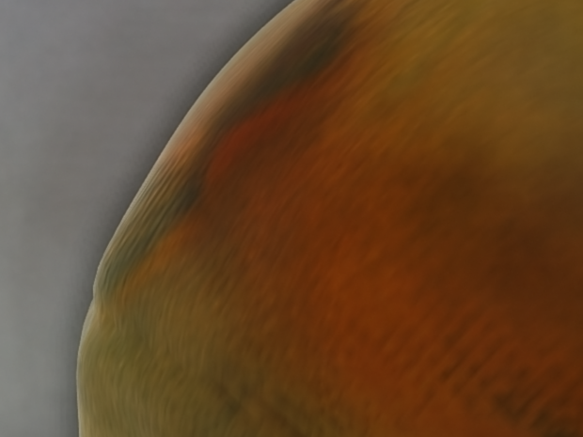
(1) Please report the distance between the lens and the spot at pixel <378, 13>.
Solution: Approx. 7.4 centimeters.
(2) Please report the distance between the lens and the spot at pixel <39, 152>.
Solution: Approx. 10.6 centimeters.
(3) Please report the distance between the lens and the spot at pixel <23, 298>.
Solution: Approx. 10.9 centimeters.
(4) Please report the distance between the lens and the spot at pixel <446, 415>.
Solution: Approx. 6.3 centimeters.
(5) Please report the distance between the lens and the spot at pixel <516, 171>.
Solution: Approx. 6.3 centimeters.
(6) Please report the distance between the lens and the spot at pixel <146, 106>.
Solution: Approx. 10.6 centimeters.
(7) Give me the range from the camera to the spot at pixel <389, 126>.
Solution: Approx. 6.7 centimeters.
